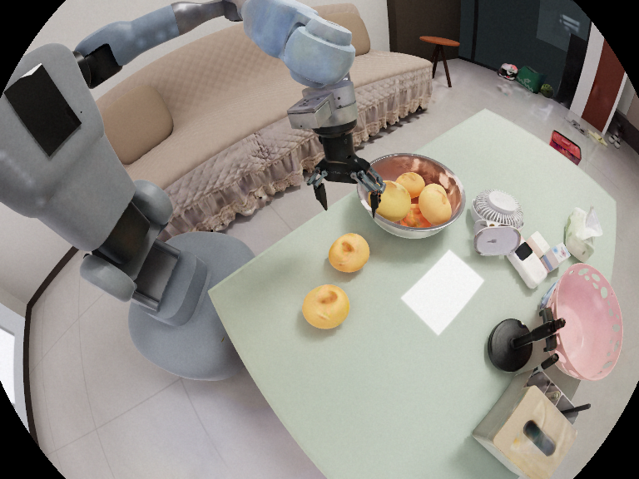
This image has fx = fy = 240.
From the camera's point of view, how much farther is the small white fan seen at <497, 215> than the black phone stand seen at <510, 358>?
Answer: 14.2 cm
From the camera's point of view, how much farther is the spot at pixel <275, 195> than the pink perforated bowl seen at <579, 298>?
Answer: 96.0 cm
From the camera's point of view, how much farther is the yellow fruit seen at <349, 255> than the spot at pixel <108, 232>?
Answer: 17.5 cm
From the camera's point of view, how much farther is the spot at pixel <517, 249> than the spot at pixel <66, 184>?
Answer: 22.0 cm
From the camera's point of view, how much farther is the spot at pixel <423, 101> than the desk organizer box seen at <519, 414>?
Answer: 123.4 cm
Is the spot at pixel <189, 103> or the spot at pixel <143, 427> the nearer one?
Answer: the spot at pixel <143, 427>
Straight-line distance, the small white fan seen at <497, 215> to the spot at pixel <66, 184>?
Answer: 85.5 cm
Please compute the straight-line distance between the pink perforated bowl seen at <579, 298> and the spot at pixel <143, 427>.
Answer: 162.7 cm
